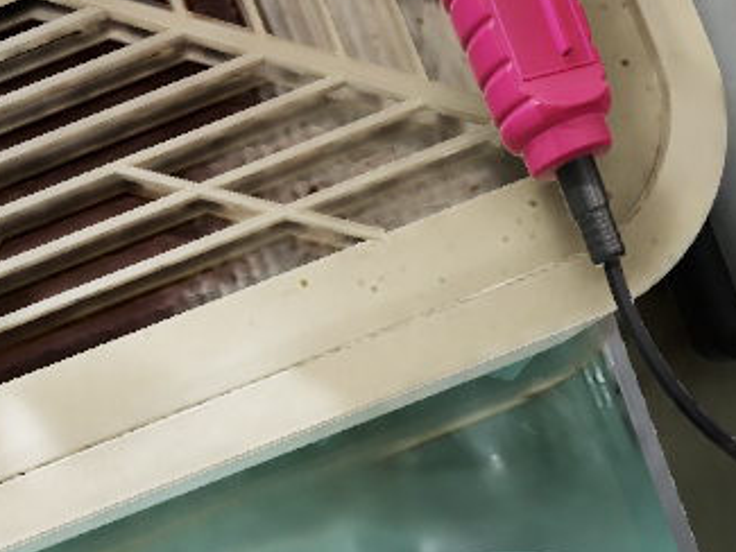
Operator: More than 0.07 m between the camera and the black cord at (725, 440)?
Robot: yes
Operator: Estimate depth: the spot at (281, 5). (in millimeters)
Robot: Close to 162 mm.
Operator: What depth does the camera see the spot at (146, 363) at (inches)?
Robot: The depth is 5.6 in.
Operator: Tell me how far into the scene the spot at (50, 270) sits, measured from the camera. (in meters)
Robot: Its depth is about 0.154 m.
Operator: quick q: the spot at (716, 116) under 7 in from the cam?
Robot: yes
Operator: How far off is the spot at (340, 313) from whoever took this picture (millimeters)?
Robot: Roughly 143 mm from the viewpoint.
